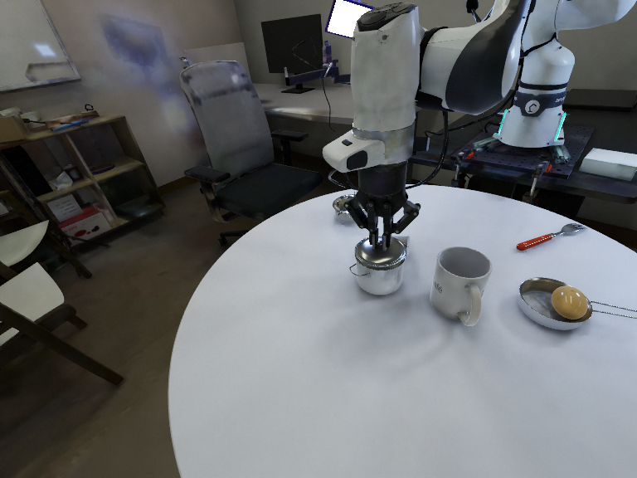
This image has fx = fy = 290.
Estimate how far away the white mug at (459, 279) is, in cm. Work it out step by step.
True size ≈ 12.3 cm
Edge pixels: (449, 317), (468, 248)
Size in pixels = √((468 − 449)² + (317 − 248)²) = 72 px
Distance from the camera = focal length × true size / size in pixels = 290 × 12.3 / 72 = 49.5 cm
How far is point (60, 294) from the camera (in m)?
1.149
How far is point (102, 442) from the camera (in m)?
1.079
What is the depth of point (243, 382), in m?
0.448
